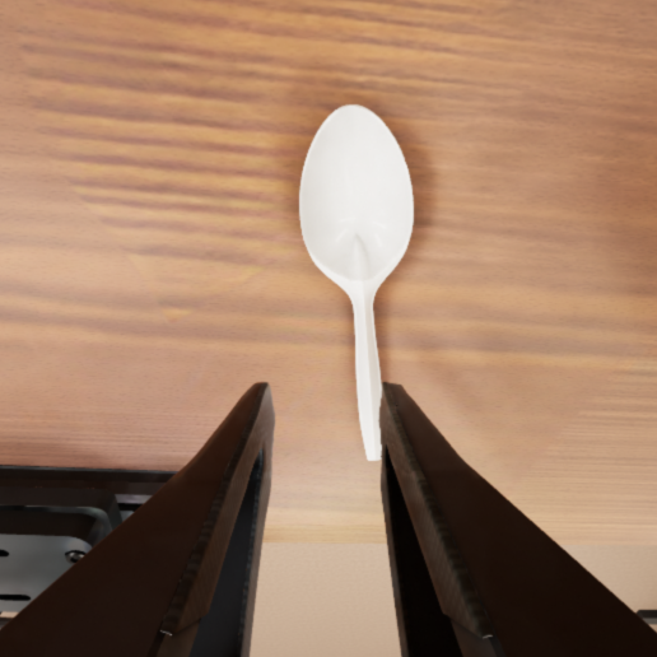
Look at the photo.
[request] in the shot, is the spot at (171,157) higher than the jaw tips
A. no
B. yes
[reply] B
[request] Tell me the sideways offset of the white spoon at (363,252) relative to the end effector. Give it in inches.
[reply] 0.5 in right
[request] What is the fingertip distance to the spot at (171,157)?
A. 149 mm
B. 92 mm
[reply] B
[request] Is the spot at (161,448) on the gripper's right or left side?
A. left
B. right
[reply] A
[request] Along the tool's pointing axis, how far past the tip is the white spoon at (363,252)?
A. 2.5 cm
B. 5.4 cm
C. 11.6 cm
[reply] B
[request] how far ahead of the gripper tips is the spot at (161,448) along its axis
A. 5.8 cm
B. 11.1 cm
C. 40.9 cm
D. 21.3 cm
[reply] A
